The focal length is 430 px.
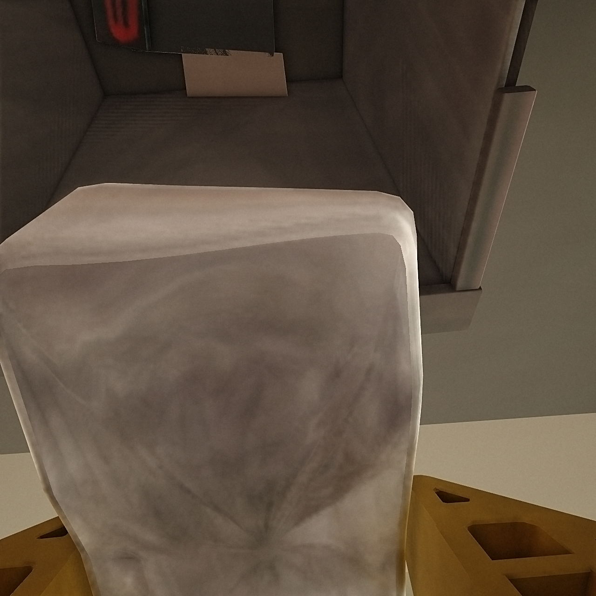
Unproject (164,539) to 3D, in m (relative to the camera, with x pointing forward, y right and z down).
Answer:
(0.064, -0.020, 0.036)

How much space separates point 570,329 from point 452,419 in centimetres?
62.3

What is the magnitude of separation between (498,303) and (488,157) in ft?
3.571

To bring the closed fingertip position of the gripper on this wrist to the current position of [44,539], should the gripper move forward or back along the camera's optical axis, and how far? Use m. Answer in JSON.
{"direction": "back", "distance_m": 0.019}

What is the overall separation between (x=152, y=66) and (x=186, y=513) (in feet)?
2.560

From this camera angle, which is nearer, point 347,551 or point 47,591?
point 47,591

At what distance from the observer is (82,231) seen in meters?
0.049

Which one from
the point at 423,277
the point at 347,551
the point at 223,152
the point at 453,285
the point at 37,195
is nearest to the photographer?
the point at 347,551

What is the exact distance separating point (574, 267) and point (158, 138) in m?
1.176

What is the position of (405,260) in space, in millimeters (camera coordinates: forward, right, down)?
(60, 15, -5)

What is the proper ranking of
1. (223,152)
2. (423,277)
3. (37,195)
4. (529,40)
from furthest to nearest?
(529,40), (223,152), (37,195), (423,277)

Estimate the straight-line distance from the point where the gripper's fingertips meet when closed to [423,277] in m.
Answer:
0.422

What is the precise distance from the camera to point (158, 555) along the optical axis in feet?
0.215

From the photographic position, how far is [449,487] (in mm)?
78

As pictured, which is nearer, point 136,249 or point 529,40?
point 136,249

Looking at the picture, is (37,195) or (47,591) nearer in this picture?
(47,591)

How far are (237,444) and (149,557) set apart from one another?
2.5cm

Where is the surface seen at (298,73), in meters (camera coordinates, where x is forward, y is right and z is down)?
(0.718, 0.001, -0.374)

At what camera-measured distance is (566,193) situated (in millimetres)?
1052

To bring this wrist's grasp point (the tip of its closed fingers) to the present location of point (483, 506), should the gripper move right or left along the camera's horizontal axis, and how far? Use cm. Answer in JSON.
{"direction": "right", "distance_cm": 3.7}

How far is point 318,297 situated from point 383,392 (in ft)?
0.058

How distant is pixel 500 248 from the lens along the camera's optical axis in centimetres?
116.6

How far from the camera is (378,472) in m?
0.068

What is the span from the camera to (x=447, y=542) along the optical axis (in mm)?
60

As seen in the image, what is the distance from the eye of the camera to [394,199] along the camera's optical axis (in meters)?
0.069

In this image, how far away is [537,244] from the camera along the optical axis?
3.825 ft

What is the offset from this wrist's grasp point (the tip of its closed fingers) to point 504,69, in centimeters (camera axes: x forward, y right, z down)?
(23.6, 16.2, -21.3)
